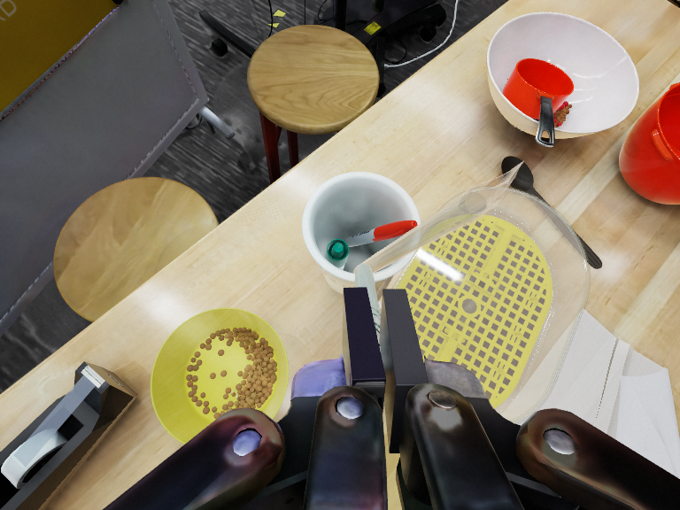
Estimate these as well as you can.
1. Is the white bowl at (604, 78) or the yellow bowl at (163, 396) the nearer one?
The yellow bowl.
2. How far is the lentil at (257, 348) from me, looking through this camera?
About 36.0 centimetres.
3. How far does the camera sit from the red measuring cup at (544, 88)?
About 45.2 centimetres.
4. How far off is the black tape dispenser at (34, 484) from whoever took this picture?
About 27.7 centimetres.
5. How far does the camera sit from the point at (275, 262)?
About 39.5 centimetres.
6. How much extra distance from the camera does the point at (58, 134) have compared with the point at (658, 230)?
About 46.9 centimetres.
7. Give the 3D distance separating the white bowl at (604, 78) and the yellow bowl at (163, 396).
About 60.4 centimetres.
